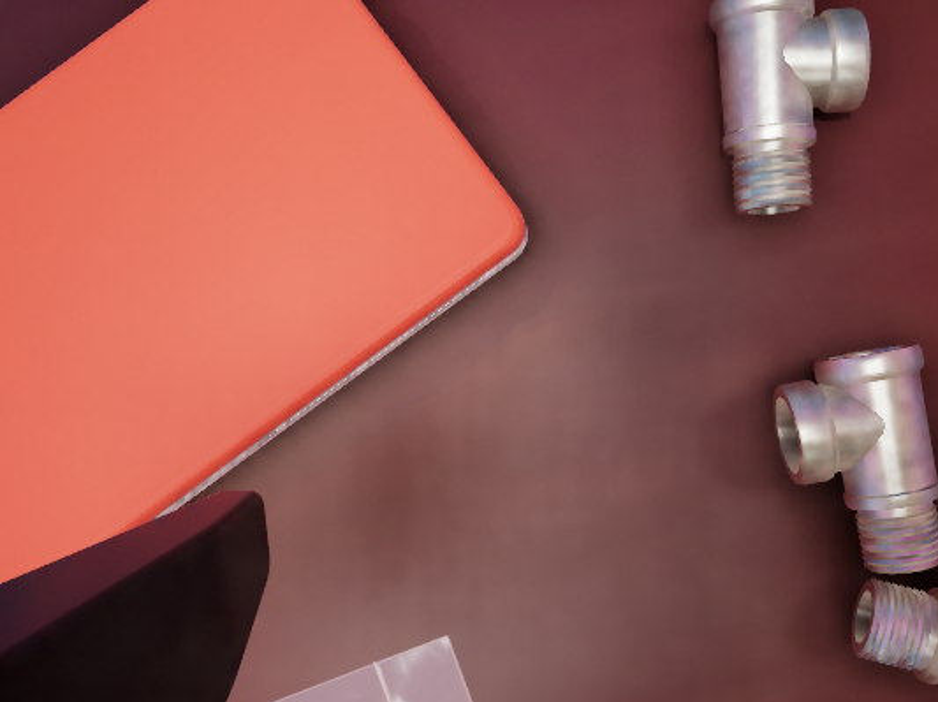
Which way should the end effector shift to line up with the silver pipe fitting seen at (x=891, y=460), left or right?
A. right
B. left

A

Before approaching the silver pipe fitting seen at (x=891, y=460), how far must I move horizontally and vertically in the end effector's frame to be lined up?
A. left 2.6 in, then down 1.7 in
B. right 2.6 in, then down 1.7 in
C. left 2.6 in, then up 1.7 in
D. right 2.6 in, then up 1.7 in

B

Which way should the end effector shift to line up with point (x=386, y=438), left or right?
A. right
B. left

B

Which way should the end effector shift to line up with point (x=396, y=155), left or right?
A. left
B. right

A

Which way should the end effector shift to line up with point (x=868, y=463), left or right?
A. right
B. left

A

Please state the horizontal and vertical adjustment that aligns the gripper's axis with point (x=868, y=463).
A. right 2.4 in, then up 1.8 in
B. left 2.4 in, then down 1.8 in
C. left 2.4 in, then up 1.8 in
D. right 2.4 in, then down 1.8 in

D

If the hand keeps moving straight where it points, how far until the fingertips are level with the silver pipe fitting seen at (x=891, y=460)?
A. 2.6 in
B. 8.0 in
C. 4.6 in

C

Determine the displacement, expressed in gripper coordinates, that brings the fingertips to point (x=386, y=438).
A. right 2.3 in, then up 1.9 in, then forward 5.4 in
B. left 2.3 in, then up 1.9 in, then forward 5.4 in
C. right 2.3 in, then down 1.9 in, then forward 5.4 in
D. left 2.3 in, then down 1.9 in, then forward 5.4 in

D

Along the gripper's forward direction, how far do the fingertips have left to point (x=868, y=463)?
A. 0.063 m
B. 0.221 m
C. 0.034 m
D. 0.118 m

D

